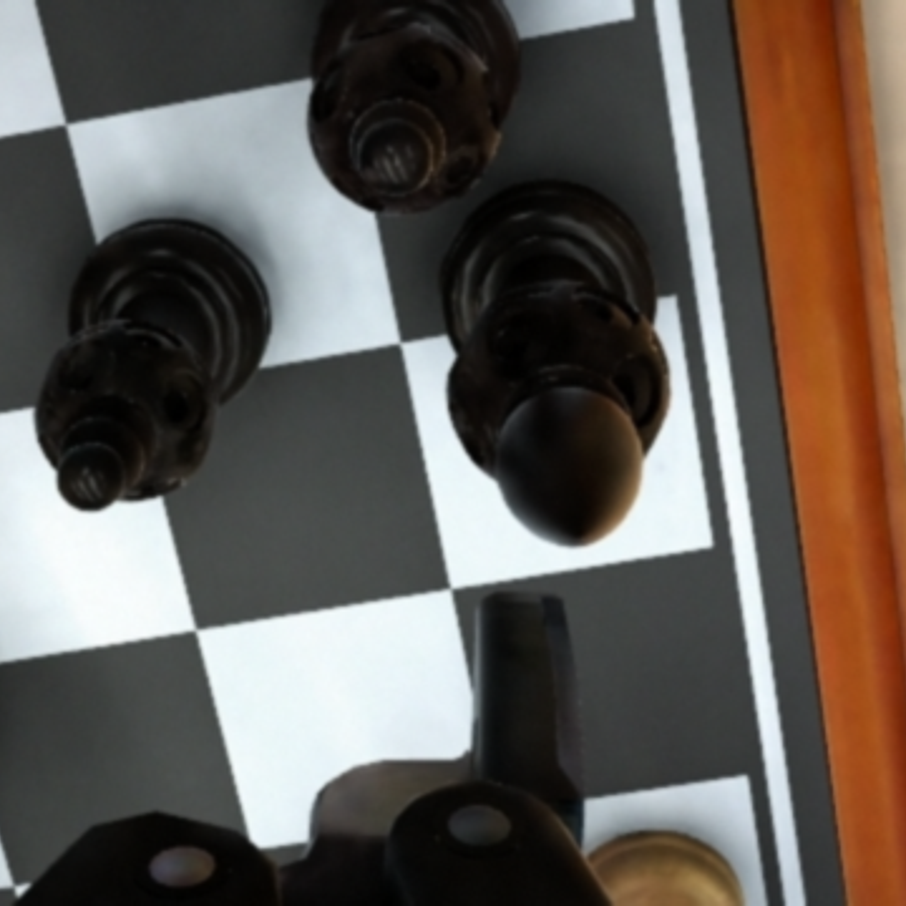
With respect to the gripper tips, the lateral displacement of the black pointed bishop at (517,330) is two centimetres to the left.
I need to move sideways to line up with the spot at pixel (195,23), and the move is six centimetres to the left.
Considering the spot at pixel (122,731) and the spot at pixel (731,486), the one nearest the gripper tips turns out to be the spot at pixel (731,486).
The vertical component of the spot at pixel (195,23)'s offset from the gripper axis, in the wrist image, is four centimetres up.
